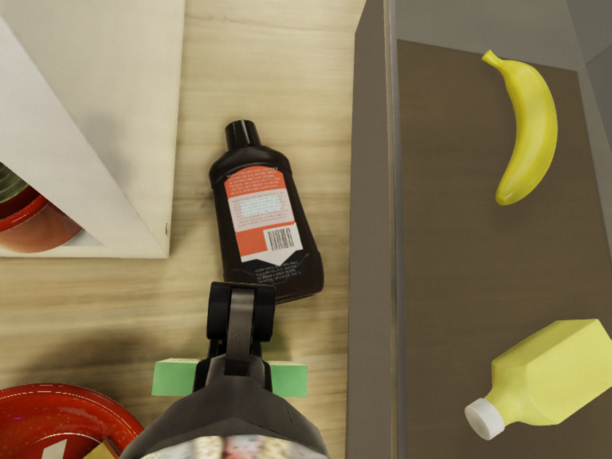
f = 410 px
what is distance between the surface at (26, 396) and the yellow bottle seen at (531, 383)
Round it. about 35 cm
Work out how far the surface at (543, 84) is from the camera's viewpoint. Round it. about 41 cm
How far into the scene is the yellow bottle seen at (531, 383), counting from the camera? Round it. about 31 cm
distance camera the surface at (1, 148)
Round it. about 14 cm
